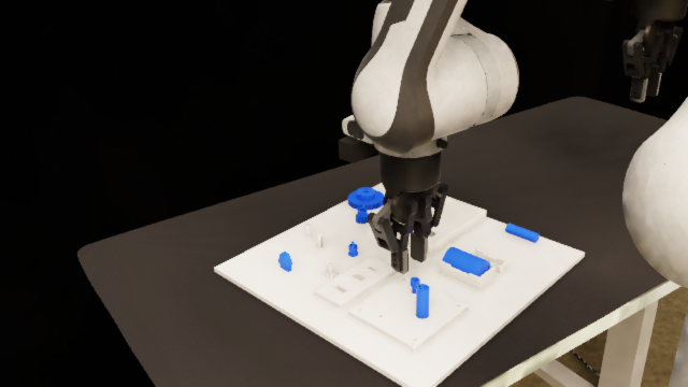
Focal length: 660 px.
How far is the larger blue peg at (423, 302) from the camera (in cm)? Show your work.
Actual size ≈ 4.6 cm
Edge pixels: (423, 283), (423, 319)
Size in pixels = 319 - 283 = 36 px
Depth = focal length · actual size / size in pixels = 660 · 4.6 / 36 = 84.3 cm
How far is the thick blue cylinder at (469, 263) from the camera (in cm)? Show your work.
Actual size ≈ 6.1 cm
Edge pixels: (445, 253), (486, 270)
Size in pixels = √((486 - 445)² + (270 - 253)²) = 44 px
Depth = focal length · actual size / size in pixels = 660 · 6.1 / 44 = 91.5 cm
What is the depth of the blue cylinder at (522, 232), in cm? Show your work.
Actual size ≈ 5.1 cm
Edge pixels: (506, 227), (538, 238)
Size in pixels = √((538 - 506)² + (238 - 227)²) = 34 px
Depth = focal length · actual size / size in pixels = 660 · 5.1 / 34 = 99.0 cm
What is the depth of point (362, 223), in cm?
105.6
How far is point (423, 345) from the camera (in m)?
0.79
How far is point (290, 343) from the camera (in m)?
0.81
